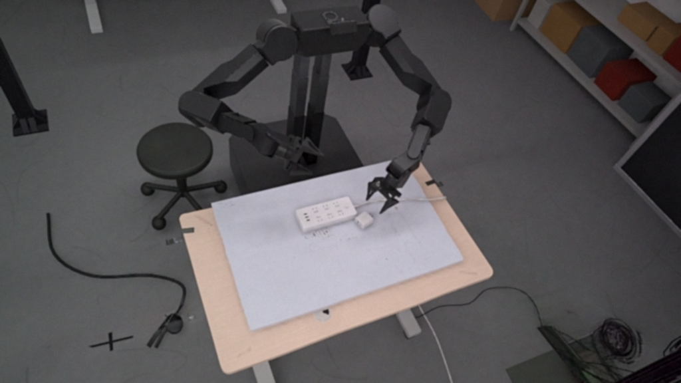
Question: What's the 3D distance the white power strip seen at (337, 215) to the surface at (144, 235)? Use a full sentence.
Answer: Between the white power strip seen at (337, 215) and the surface at (144, 235), the distance is 1.10 m.

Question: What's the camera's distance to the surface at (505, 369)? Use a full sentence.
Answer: From where the picture was taken, the surface at (505, 369) is about 2.14 m away.

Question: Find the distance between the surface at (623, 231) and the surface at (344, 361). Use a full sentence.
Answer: The surface at (623, 231) and the surface at (344, 361) sit about 1.84 m from each other.

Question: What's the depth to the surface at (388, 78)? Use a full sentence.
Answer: The depth at the surface at (388, 78) is 3.33 m.

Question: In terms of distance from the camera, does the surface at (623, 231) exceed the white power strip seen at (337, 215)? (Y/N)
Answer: Y.

